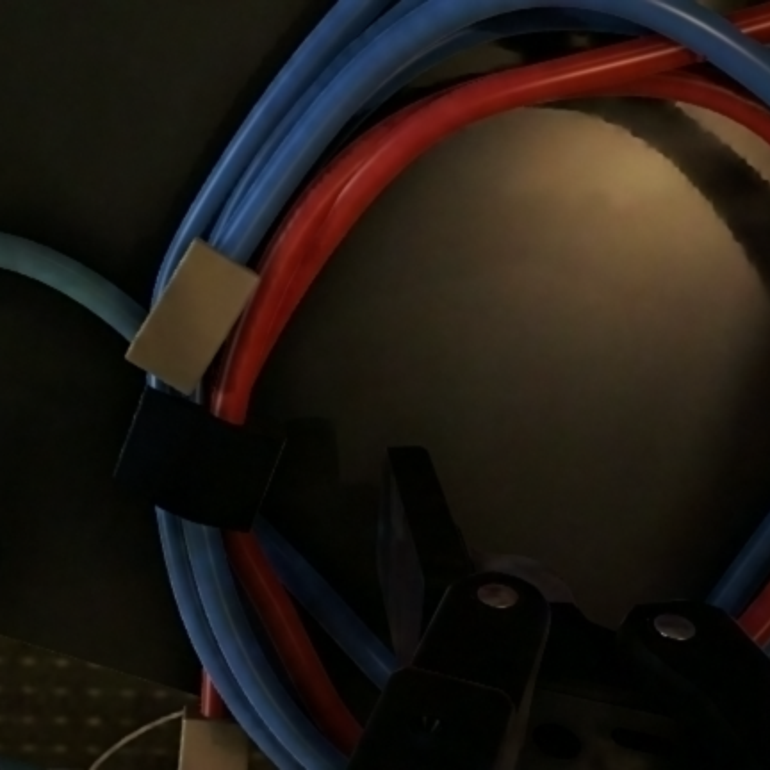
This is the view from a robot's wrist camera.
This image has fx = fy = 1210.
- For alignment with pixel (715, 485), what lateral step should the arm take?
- 3.6 in to the right or so.
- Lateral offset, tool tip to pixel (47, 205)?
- Just about 0.9 in to the left.
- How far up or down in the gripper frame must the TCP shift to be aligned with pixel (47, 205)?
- I'd say 1.4 in up.
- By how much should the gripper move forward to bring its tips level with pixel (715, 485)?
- Still 0.7 in.
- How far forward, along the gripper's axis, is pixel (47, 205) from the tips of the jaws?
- I'd say 1.2 in.
